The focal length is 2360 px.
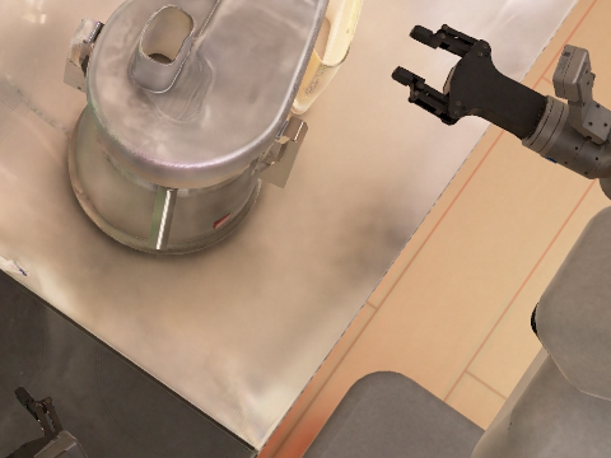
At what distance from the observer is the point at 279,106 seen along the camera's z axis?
7.501ft

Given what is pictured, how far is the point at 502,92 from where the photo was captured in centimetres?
235.0

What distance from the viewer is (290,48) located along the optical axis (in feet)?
7.54

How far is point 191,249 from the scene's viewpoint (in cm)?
248.9

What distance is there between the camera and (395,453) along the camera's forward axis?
3.06m

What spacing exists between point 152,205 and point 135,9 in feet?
0.69

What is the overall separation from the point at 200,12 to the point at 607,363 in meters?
0.66

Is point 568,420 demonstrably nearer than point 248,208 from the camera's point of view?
Yes

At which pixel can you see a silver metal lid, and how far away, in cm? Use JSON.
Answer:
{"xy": [161, 129], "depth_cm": 227.0}

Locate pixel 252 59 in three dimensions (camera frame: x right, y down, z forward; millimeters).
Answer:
(-51, -165, 2293)

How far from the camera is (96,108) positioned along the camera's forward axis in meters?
2.27

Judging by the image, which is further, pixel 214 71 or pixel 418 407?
pixel 418 407

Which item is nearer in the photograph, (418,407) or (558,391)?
(558,391)

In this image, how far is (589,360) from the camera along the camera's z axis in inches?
72.99

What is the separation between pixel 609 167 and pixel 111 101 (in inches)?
19.69

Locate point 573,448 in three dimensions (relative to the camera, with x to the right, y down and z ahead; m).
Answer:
(0.224, 0.184, 1.979)

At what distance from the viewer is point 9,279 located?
2.47 meters

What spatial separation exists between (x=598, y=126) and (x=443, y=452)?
85.3cm
